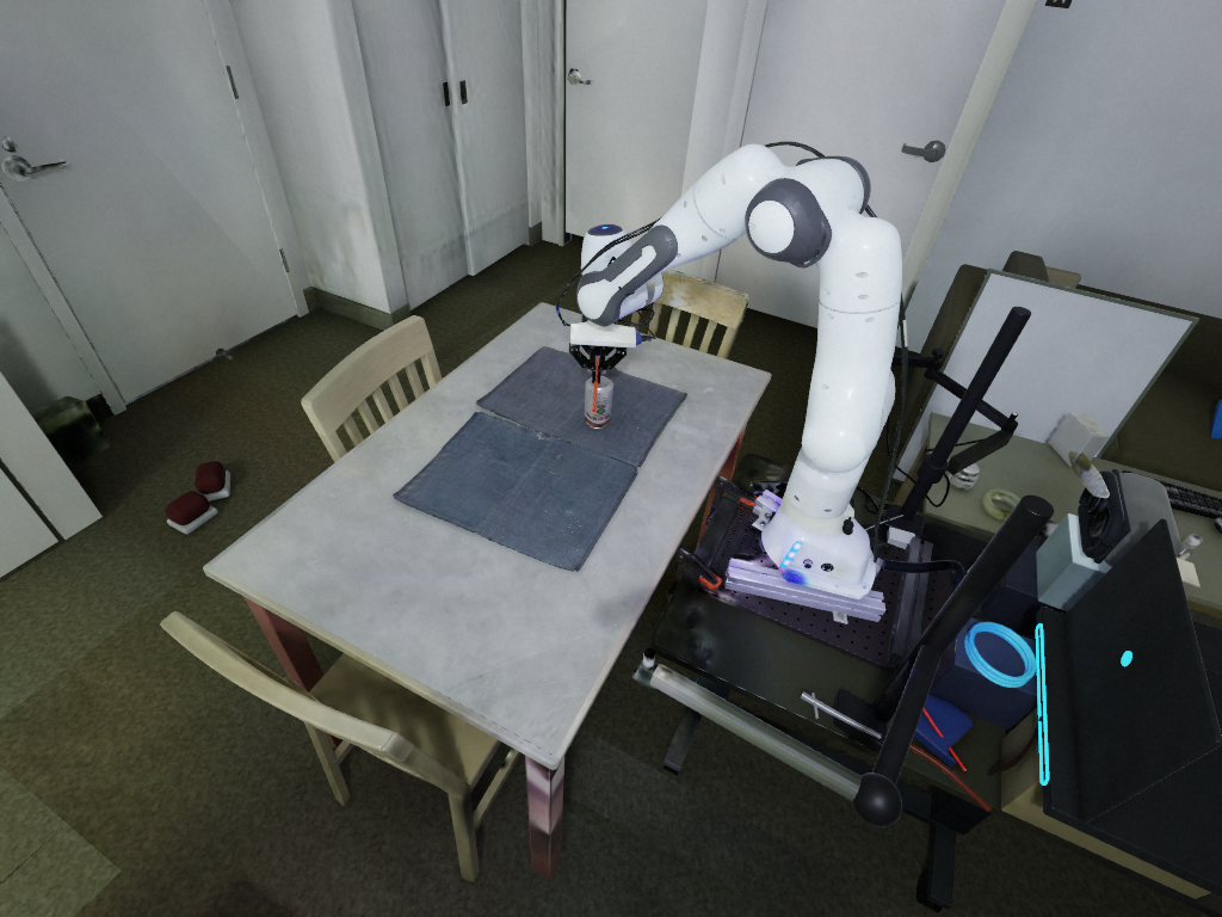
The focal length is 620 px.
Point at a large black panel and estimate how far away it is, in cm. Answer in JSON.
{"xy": [1164, 743], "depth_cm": 71.4}
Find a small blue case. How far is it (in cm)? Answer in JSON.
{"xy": [939, 709], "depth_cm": 103.9}
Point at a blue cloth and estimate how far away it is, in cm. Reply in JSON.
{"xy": [532, 480], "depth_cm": 137.4}
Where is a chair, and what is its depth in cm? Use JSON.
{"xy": [444, 750], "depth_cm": 123.3}
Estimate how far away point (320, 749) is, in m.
1.37
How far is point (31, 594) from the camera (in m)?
1.93
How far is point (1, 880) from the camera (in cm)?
139.6
